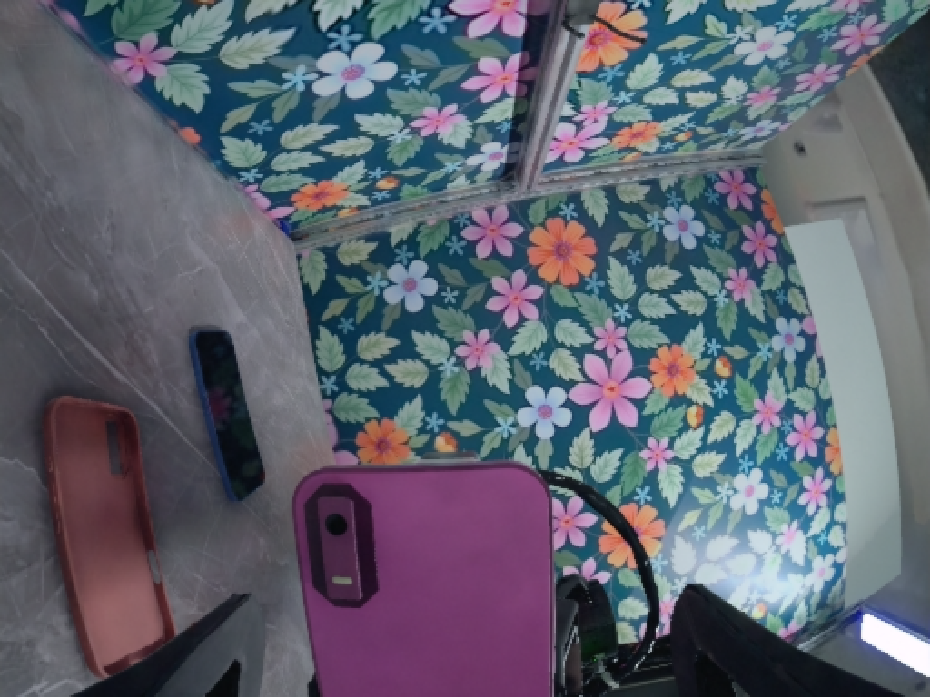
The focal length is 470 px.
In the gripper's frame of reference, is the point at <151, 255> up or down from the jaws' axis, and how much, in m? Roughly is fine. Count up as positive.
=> 0.05
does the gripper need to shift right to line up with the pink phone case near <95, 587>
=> No
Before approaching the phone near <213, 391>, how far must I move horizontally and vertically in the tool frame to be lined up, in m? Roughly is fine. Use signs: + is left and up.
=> (0.21, -0.07)
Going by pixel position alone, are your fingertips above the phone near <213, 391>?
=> No
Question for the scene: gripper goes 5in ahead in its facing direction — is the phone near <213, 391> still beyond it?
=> Yes
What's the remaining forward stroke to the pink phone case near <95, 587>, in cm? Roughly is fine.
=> 6
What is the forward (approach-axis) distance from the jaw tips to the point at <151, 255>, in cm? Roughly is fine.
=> 25
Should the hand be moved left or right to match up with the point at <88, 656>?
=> left
